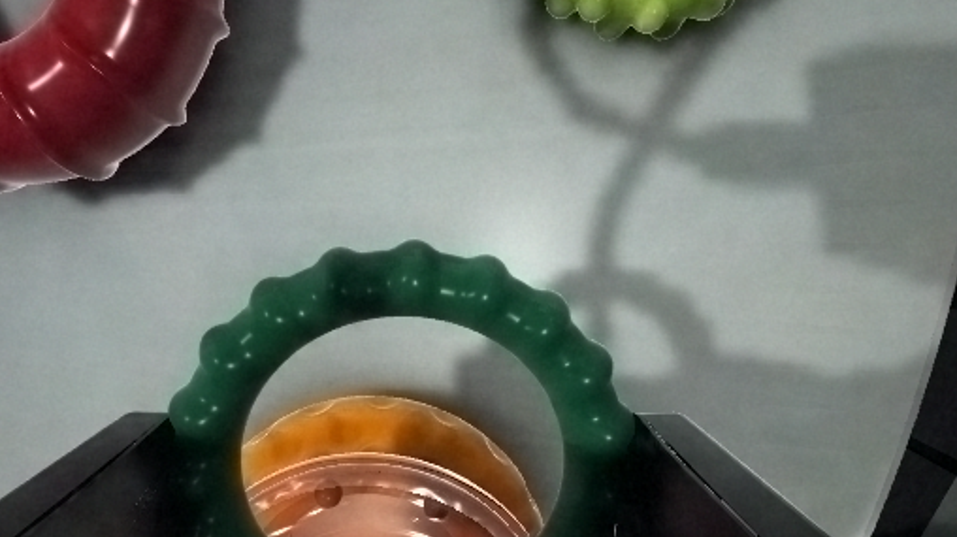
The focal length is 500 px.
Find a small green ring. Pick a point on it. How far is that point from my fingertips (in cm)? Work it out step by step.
Where the fingertips would meet: at (405, 465), depth ≈ 7.2 cm
Small green ring: at (347, 298), depth ≈ 5.5 cm
Forward = object depth - fingertip depth = 5.5 - 7.2 = -1.7 cm
Right of the fingertips ≈ -0.6 cm
Down from the fingertips ≈ -2.3 cm
Total distance = √(forward² + right² + down²) = √((-1.7)² + (-0.6)² + (-2.3)²) = 2.9 cm
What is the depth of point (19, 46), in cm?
9.0
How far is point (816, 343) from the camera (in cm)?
12.8
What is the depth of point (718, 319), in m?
0.13
